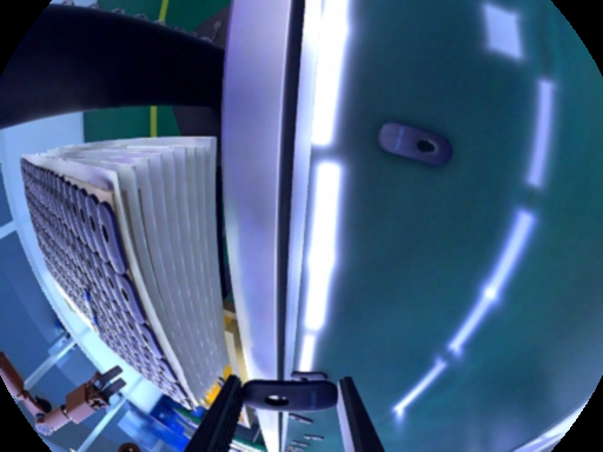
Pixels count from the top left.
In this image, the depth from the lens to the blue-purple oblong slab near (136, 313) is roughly 15.0 centimetres.
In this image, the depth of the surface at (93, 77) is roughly 15.4 centimetres.
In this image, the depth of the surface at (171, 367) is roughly 19.3 centimetres.
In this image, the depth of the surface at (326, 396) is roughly 10.3 centimetres.
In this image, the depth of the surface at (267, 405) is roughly 10.2 centimetres.
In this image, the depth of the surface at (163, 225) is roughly 15.9 centimetres.
